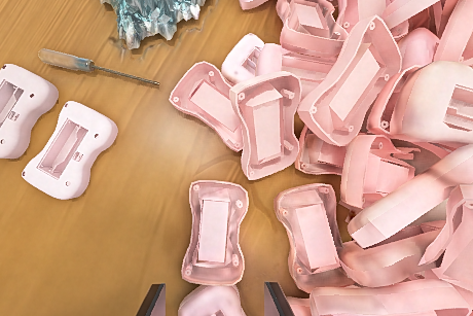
(1) For my depth test, please say which of the small screwdriver and the pink case @ <266, 108> is the farther object.
Solution: The small screwdriver.
(2) What size is the pink plastic case @ <67, 181> along its longest edge?
Solution: Maybe 8 cm.
(3) How far does the camera sit from the pink plastic case @ <67, 181>?
Solution: 17 cm from the camera.
